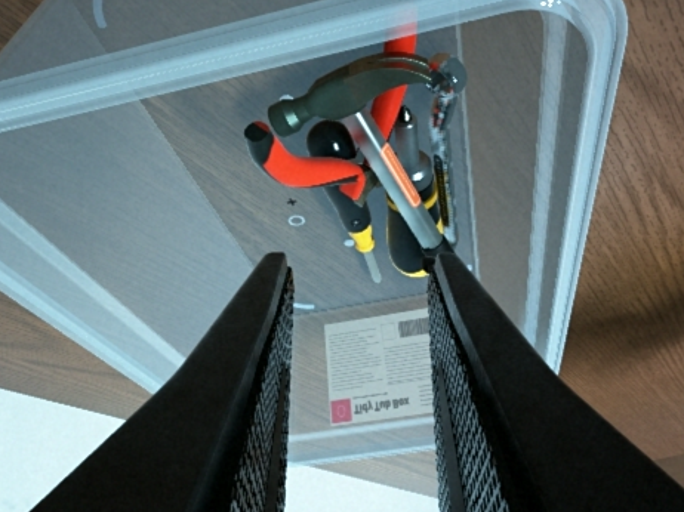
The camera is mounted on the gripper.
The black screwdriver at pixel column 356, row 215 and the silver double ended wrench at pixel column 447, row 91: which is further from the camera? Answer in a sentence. Of the black screwdriver at pixel column 356, row 215 and the silver double ended wrench at pixel column 447, row 91, the one sitting further away is the black screwdriver.
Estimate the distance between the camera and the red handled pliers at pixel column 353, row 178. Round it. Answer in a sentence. Looking through the camera, the red handled pliers at pixel column 353, row 178 are about 0.24 meters away.
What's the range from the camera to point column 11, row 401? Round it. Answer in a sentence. In camera coordinates, point column 11, row 401 has a depth of 0.51 meters.
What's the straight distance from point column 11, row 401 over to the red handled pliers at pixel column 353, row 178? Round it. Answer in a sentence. The real-world distance between point column 11, row 401 and the red handled pliers at pixel column 353, row 178 is approximately 0.44 meters.
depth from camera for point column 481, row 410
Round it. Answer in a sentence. From the viewpoint of this photo, point column 481, row 410 is 0.06 meters away.
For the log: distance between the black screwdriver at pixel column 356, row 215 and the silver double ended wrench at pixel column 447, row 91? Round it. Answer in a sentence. distance from the black screwdriver at pixel column 356, row 215 to the silver double ended wrench at pixel column 447, row 91 is roughly 0.09 meters
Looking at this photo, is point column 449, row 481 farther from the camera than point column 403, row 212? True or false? false
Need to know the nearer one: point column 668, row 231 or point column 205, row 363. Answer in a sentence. Between point column 668, row 231 and point column 205, row 363, the one that comes first in depth is point column 205, row 363.
